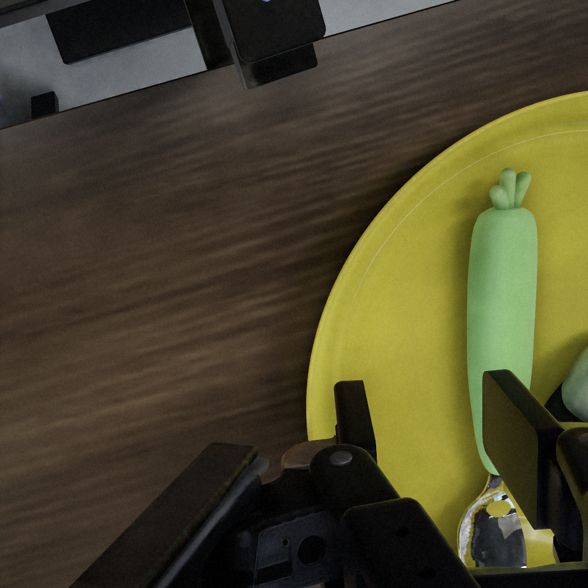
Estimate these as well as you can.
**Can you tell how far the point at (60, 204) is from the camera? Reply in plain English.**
19.5 centimeters.

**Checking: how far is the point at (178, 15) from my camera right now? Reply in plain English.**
It's 79.3 centimeters away.

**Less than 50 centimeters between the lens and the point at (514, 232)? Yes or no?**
Yes.

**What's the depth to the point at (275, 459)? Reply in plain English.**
Roughly 22.6 centimeters from the viewpoint.

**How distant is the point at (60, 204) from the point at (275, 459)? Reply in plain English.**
That's roughly 10.8 centimeters.

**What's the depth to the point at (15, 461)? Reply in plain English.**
Depth: 21.4 centimeters.

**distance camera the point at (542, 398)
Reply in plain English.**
The camera is 22.6 centimeters from the point at (542, 398).

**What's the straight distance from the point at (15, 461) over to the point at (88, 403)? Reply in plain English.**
They're about 3.1 centimeters apart.

